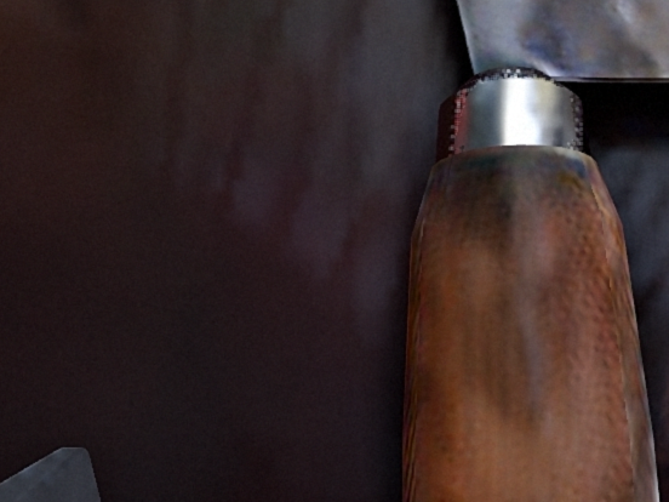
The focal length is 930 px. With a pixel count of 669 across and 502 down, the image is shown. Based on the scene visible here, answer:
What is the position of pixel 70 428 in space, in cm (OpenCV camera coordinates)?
(-4.2, 2.9, 15.3)

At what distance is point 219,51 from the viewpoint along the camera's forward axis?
0.540 ft

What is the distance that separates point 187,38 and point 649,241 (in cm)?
8.6

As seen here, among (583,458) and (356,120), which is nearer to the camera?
(583,458)

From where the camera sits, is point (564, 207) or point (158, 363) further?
point (158, 363)

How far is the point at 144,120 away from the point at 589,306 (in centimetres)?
8.4

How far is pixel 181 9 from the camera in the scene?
0.17 metres

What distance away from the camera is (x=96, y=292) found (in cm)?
15.7

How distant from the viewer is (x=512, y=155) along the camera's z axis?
0.13 m

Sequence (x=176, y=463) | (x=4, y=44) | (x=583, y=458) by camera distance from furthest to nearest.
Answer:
(x=4, y=44) → (x=176, y=463) → (x=583, y=458)

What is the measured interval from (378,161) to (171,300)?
0.135 ft

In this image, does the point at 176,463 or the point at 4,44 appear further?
the point at 4,44

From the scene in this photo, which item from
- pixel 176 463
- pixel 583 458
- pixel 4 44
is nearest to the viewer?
pixel 583 458

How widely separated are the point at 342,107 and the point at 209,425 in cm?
5.7

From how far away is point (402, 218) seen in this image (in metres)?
0.15

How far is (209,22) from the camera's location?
166 millimetres

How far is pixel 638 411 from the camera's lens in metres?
0.12

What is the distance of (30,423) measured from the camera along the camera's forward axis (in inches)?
6.05

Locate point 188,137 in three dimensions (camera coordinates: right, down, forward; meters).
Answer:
(-0.024, -0.019, 0.162)

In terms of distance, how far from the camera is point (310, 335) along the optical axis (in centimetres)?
15.2

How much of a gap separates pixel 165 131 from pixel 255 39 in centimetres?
2.2

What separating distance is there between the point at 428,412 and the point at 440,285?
0.02 meters

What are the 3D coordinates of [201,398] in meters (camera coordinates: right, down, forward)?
(-0.021, 0.024, 0.151)
